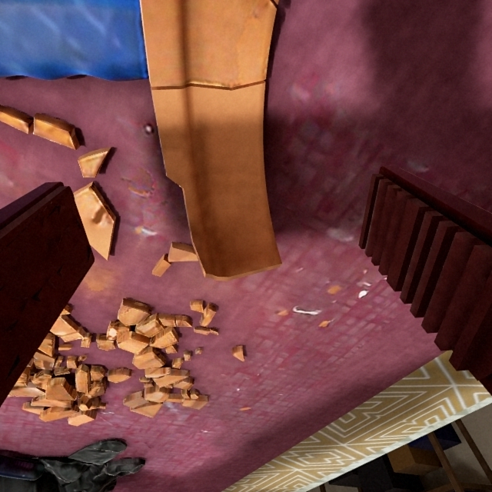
The left-right offset of the shard seen at column 131, row 315 with respect to the end effector is 0.05 m left.
The fingertips would draw even with the shard seen at column 131, row 315 after a forward move of 0.05 m.
You point straight at point column 18, row 47 after moving 0.05 m left and 0.04 m up.
Point column 111, row 458 is at a depth of 0.28 m.
With respect to the fingers, point column 15, row 93 is located on the left.
The side of the gripper that point column 111, row 458 is on is the left.
Along the gripper's pointing direction, point column 15, row 93 lies ahead of the fingertips by 0.04 m.
From the viewpoint of this photo, point column 18, row 47 is 0.08 m away.
